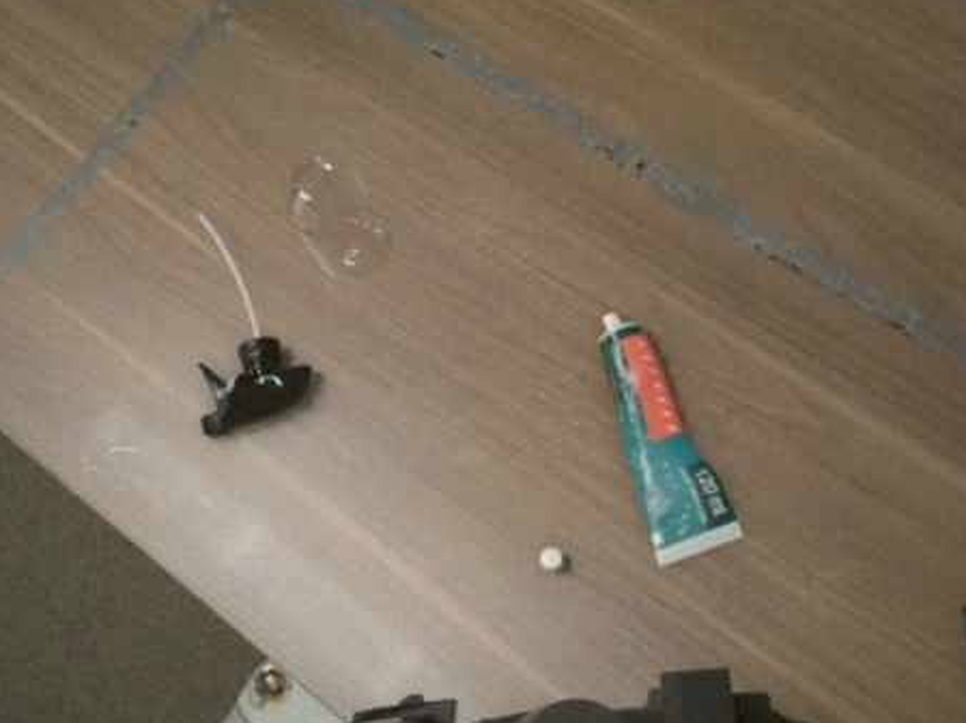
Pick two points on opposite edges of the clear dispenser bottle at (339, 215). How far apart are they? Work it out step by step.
Real span: about 5.9 cm
Opposite edges: (303, 239), (371, 194)
Span in the image = sqrt((371 - 303)^2 + (239 - 194)^2) = 82 px
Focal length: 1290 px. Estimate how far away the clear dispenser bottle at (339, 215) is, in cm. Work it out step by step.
Distance from the camera = focal length * real span / span in the image = 1290 * 5.9 / 82 = 92.8 cm
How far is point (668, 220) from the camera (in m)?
0.97
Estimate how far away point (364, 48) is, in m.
1.06
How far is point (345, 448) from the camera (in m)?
0.96
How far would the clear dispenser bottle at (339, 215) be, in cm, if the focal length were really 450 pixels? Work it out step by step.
Distance from the camera = focal length * real span / span in the image = 450 * 5.9 / 82 = 32.4 cm
